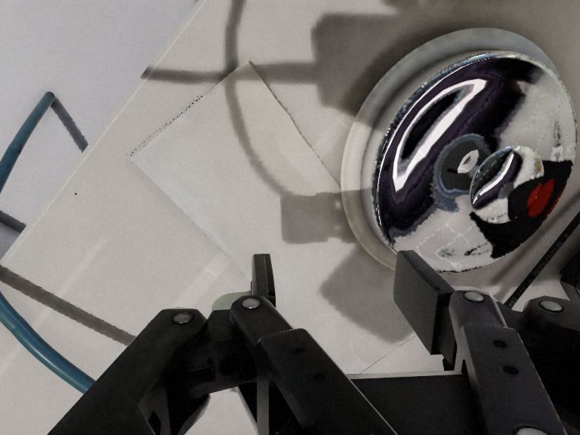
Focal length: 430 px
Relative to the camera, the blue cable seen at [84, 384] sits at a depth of 21.5 centimetres.
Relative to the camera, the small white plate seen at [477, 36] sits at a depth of 23.2 centimetres.
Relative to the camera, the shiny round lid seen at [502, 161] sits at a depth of 21.7 centimetres.
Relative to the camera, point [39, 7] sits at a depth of 32.3 centimetres.
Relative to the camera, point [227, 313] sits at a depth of 12.2 centimetres.
